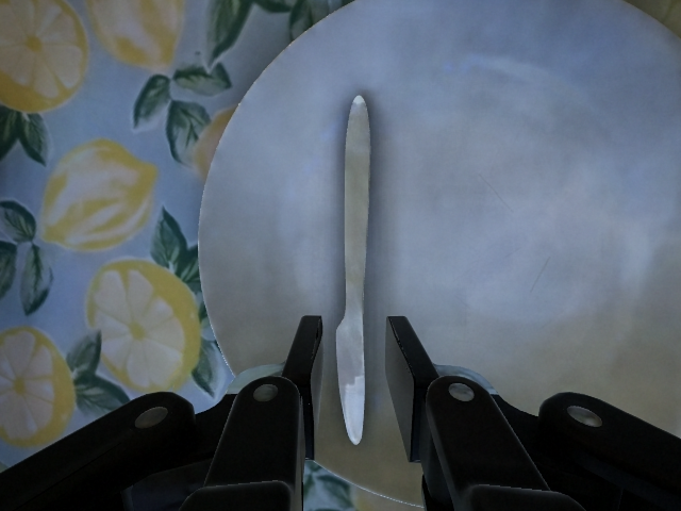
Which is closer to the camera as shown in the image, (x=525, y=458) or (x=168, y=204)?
(x=525, y=458)

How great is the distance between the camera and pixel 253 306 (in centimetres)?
14.0

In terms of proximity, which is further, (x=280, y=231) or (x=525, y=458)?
(x=280, y=231)

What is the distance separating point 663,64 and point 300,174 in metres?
0.146

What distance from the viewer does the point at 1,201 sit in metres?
0.183

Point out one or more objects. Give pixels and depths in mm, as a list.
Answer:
- knife (350, 364): 128 mm

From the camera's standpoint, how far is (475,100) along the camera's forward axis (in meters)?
0.130

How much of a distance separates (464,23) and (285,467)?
0.160 metres

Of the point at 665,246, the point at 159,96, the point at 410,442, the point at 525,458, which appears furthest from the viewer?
the point at 159,96

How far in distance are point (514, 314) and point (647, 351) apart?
48mm

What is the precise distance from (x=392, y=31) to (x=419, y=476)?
0.631 feet

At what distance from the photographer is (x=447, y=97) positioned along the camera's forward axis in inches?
5.16

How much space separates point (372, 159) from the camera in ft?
0.455

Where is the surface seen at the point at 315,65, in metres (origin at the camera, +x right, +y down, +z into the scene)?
(-0.011, -0.084, 0.127)

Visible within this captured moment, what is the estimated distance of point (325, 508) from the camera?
15.9 centimetres

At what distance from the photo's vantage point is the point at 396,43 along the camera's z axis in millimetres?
125

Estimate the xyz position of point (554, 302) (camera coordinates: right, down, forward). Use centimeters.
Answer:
(9.6, 2.1, 12.9)

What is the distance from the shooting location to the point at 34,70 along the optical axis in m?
0.177
